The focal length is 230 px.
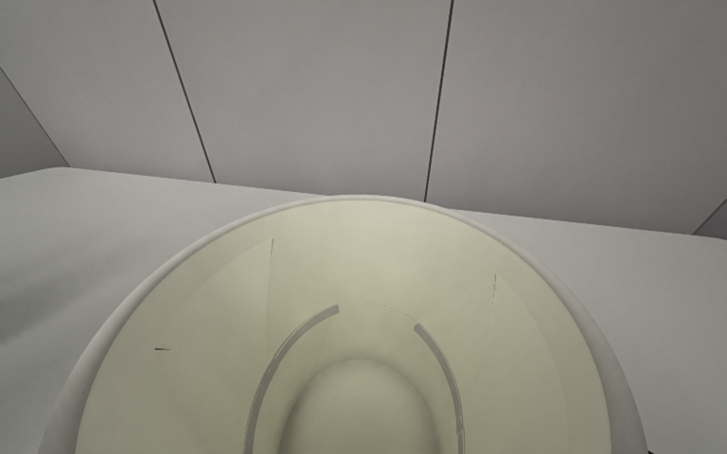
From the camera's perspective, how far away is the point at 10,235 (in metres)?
0.29

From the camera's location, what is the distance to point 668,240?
27.9cm

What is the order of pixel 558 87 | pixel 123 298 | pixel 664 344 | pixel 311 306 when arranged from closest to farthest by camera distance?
pixel 311 306 < pixel 664 344 < pixel 123 298 < pixel 558 87

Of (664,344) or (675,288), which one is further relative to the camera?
(675,288)

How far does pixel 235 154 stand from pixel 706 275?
2.077ft

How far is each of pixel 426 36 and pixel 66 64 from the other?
619 millimetres

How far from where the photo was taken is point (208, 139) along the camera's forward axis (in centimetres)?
41.4

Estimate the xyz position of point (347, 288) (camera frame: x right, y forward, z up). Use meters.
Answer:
(-0.006, 0.084, -0.022)

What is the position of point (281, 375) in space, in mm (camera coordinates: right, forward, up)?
(-27, 75, -49)

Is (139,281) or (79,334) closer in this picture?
(79,334)

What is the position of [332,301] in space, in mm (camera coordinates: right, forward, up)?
(-11, 85, -28)

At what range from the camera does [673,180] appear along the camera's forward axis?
1.005 ft

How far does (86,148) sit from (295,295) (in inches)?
29.64

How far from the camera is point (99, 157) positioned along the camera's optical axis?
1.668ft

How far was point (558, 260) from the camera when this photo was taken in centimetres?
24.7

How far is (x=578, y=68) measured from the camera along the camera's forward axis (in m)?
0.28

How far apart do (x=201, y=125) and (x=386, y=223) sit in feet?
1.56

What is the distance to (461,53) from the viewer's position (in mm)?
297

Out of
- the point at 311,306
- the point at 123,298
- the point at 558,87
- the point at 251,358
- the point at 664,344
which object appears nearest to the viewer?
the point at 251,358

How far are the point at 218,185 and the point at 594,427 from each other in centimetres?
50.9

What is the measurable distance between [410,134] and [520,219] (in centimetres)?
20.2

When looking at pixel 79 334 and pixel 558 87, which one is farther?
pixel 558 87

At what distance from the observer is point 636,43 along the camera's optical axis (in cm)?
25.3
